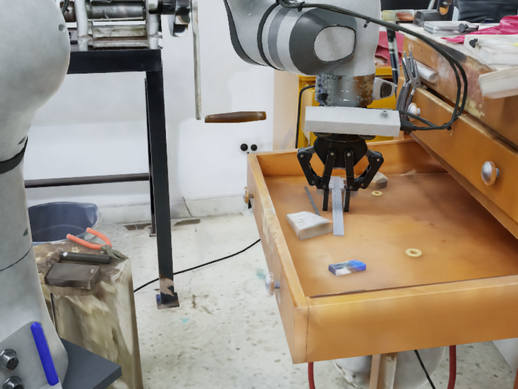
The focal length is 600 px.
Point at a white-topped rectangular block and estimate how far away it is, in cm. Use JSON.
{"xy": [303, 224], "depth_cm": 89.4}
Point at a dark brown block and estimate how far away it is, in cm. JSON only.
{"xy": [85, 277], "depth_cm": 128.1}
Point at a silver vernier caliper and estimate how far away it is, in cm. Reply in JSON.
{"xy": [334, 181], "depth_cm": 108.2}
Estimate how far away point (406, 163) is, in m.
1.128
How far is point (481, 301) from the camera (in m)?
0.658
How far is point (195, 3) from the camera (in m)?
1.512
